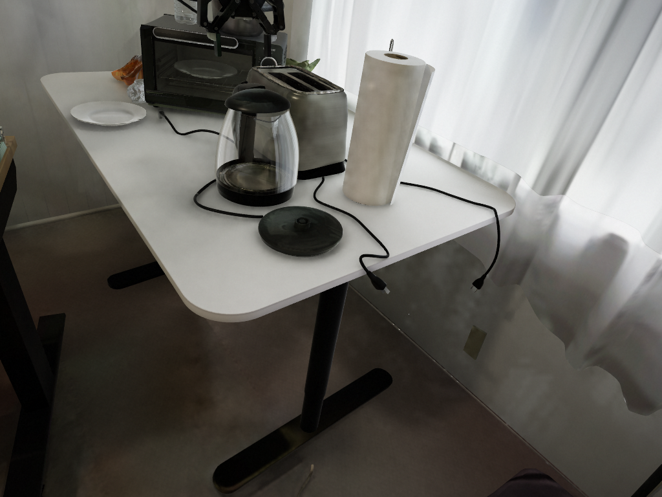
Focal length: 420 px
Input: Could you tell me how long the white paper towel roll @ <389, 92> is in the real world?
Output: 11.4 inches
Input: The glass kettle @ <271, 145> less wide than 10 inches? Reply YES or NO.
Output: YES
Input: Tell me the distance between the camera and the white paper towel roll @ <389, 92>.
Output: 29.4 inches
Input: How much distance separates the camera from the glass kettle @ <271, 145>?
Output: 29.7 inches
